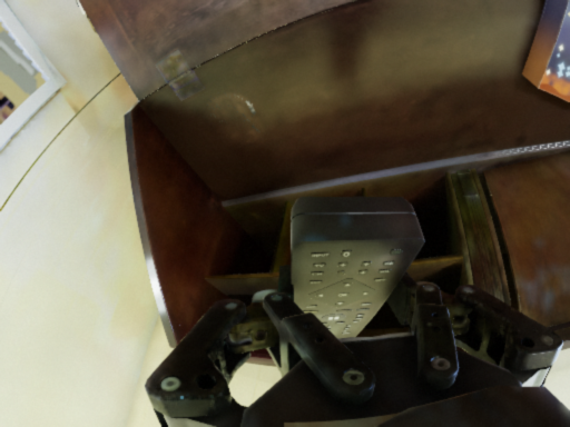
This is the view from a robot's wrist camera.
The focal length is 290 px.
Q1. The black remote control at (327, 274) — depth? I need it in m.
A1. 0.127 m.

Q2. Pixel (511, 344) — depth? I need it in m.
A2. 0.072 m.

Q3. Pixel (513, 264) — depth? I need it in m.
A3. 0.244 m.

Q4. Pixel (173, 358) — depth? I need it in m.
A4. 0.077 m.

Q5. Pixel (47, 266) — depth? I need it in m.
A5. 0.531 m.

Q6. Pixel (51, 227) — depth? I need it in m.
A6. 0.557 m.

